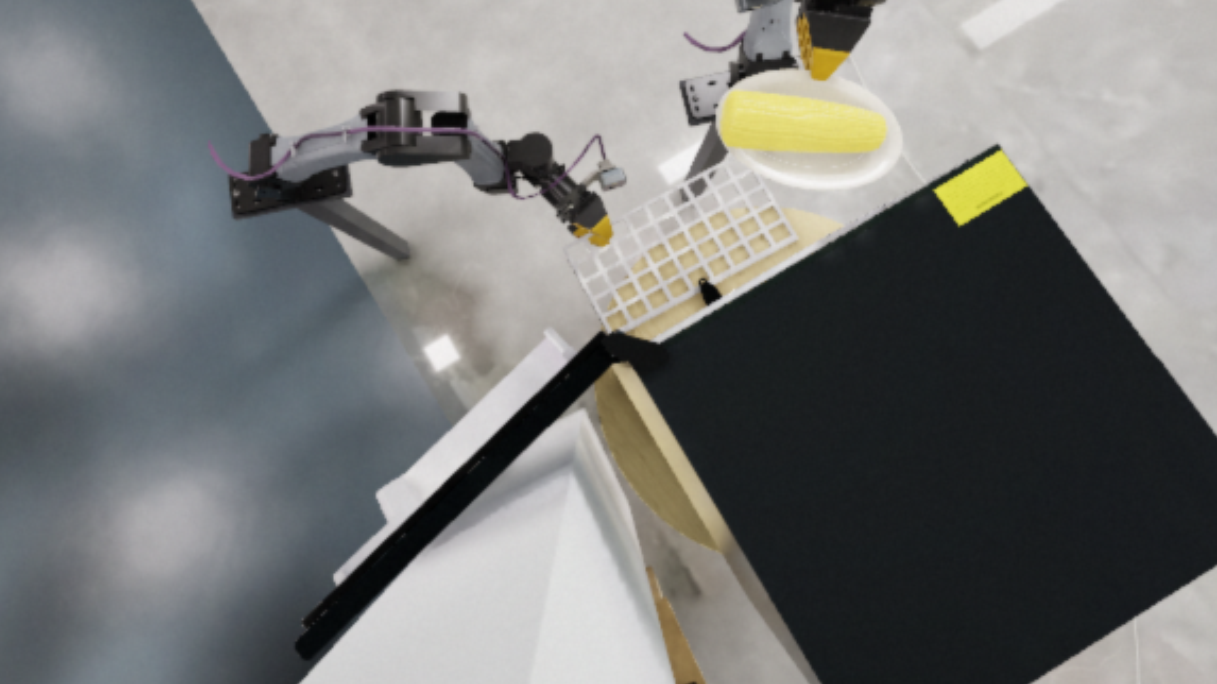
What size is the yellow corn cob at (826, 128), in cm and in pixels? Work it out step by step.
Real span ≈ 15.8 cm
Opposite edges: (720, 117), (885, 135)
Span in the image = √((885 - 720)² + (135 - 117)²) = 166 px
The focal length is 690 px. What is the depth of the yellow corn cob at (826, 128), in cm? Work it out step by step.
Depth = focal length · real span / span in the image = 690 · 15.8 / 166 = 65.7 cm
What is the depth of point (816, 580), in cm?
60.7
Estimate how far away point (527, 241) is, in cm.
189.3
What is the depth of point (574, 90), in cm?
195.7
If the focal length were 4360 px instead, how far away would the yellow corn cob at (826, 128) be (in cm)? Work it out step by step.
Depth = focal length · real span / span in the image = 4360 · 15.8 / 166 = 415.0 cm
